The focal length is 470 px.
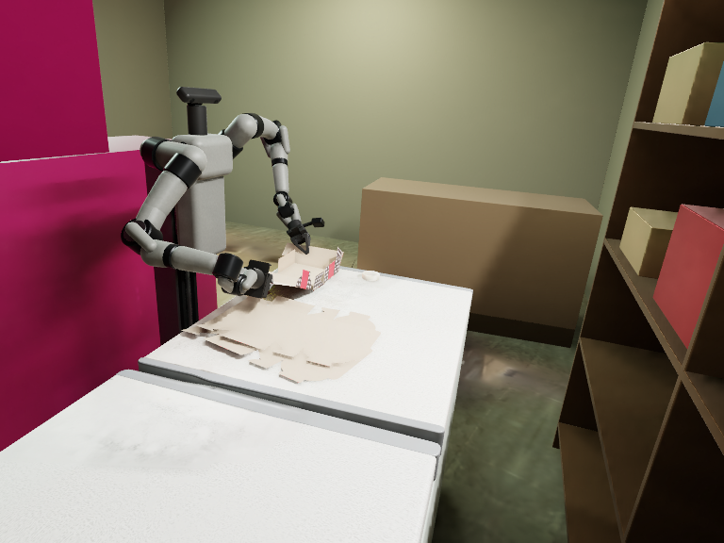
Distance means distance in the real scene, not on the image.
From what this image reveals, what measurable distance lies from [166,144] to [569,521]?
178.7 centimetres

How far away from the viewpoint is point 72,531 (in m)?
0.652

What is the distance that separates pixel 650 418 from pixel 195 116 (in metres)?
1.713

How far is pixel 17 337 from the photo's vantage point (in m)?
1.640

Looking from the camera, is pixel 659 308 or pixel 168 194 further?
pixel 168 194

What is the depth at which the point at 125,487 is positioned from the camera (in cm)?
72.8

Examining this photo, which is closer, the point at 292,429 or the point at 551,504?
the point at 292,429

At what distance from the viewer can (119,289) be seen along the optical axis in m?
2.066

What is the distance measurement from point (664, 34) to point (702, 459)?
1388 mm

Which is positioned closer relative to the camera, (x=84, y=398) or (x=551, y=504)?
(x=84, y=398)

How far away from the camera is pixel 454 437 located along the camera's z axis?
218.4 centimetres

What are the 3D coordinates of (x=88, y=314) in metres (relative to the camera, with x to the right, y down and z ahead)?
(-1.125, 0.176, 1.922)

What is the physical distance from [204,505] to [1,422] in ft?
4.556

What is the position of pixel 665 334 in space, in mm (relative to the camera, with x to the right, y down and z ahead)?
(662, 137, 1023)

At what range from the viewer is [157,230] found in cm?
127.5

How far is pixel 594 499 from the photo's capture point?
170.1cm

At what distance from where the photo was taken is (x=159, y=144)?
137.7 cm

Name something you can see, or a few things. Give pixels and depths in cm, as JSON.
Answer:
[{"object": "cardboard blank", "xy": [256, 331], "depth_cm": 123.5}]
